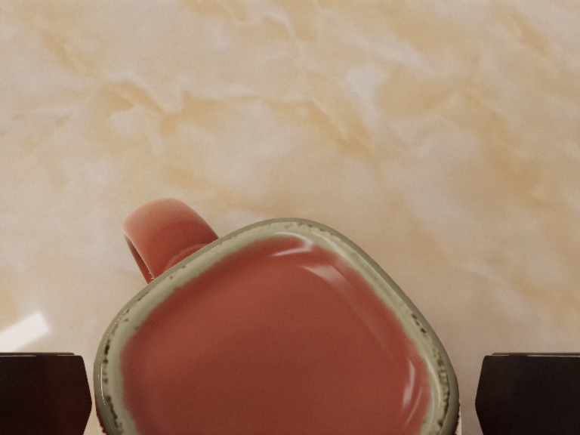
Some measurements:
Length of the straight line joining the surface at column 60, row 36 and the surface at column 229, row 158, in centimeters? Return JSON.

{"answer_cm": 8.3}

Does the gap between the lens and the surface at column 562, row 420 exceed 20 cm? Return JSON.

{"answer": false}

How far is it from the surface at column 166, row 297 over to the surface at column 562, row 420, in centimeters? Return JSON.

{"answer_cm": 5.3}

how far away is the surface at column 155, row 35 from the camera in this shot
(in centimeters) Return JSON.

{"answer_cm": 24.3}

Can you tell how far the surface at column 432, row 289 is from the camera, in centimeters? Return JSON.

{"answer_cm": 19.3}

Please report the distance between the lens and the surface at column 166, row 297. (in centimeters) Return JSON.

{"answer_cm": 9.5}

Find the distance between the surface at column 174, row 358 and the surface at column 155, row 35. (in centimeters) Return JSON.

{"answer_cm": 17.6}

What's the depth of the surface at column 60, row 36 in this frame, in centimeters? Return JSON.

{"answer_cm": 24.4}

